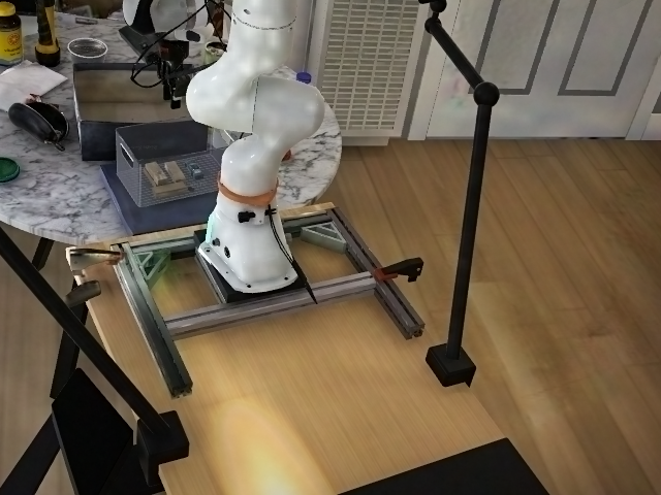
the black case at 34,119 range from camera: 2.22 m
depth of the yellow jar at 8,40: 2.46 m
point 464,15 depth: 3.61 m
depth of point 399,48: 3.45 m
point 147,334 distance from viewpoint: 1.72 m
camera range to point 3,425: 2.51 m
